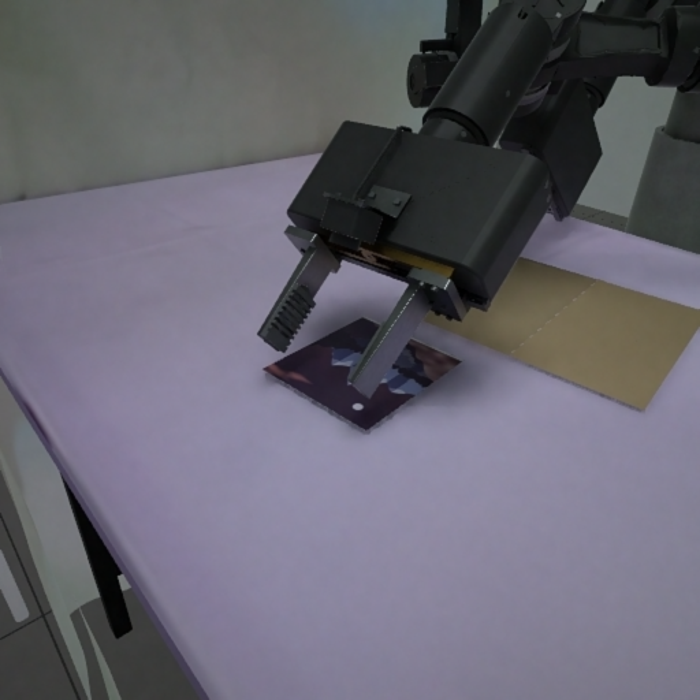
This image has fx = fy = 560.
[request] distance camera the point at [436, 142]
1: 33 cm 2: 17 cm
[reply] 1
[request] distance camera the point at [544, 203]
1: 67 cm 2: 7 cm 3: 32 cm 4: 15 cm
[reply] 3
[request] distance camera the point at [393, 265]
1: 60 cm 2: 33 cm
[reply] 2
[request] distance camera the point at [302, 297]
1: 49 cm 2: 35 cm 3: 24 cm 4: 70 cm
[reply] 2
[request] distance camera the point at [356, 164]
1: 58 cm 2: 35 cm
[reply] 2
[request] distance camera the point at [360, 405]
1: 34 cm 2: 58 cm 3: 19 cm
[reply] 1
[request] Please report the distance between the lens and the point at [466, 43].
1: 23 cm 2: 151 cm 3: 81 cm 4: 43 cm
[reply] 3
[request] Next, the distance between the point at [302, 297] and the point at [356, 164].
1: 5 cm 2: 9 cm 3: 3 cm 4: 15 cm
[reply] 2
